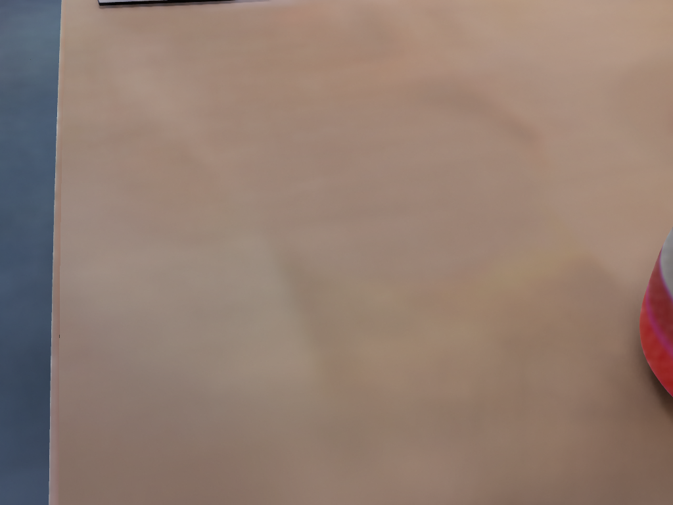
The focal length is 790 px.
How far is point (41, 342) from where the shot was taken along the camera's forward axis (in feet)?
3.904

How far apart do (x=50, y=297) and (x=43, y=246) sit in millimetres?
130

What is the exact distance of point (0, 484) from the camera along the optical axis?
1.011 meters

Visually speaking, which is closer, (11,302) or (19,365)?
(19,365)

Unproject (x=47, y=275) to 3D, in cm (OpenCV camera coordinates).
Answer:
(-47.3, 3.7, 129.9)

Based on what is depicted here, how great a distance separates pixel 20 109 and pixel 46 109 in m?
0.056

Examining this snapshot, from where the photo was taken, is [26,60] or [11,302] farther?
[26,60]

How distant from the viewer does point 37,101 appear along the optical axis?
5.567ft

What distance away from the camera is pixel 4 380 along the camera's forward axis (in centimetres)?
113.6

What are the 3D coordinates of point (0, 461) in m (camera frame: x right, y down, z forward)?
(-0.440, 0.273, 1.037)

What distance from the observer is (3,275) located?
129.6cm

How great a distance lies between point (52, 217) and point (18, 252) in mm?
99

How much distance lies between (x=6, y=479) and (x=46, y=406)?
11.6cm

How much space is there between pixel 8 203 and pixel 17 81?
1.473ft

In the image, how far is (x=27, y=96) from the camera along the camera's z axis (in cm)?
171.0

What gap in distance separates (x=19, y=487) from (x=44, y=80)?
104.6 centimetres

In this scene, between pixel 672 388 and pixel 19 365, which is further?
pixel 19 365

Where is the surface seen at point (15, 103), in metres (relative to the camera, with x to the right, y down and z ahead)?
(-0.684, -0.317, 1.690)

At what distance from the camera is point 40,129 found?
161.6cm

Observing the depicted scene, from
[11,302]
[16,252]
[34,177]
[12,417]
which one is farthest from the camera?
[34,177]

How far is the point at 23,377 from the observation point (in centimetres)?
114.1

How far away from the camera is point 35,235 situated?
137.3 cm

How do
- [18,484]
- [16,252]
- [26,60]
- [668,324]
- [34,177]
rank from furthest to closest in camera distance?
[26,60] > [34,177] > [16,252] > [18,484] > [668,324]
